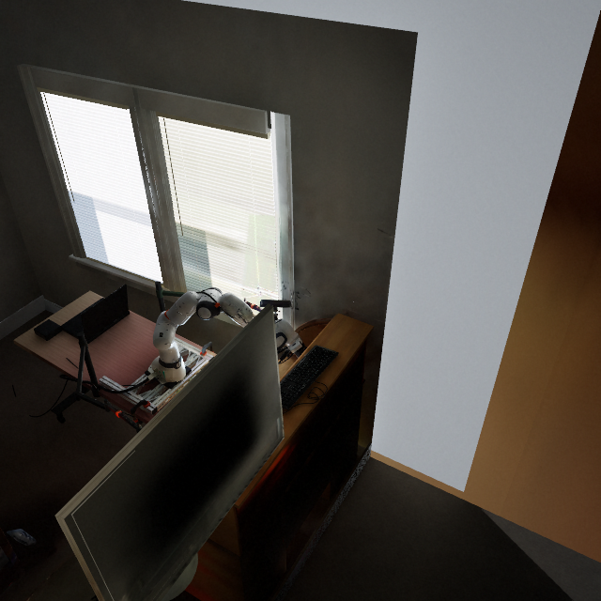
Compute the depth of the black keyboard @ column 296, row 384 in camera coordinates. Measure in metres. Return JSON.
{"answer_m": 2.8}
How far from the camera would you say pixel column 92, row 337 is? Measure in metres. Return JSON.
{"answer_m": 3.7}
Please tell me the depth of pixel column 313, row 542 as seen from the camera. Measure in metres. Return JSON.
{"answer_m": 3.4}
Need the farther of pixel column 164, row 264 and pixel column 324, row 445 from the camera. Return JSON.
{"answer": "pixel column 164, row 264"}
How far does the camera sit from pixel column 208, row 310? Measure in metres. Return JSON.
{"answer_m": 3.0}
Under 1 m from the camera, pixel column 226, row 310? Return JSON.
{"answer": false}
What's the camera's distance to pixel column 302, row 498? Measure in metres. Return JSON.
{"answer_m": 3.1}
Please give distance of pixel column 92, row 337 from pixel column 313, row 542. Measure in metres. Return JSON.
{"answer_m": 1.8}
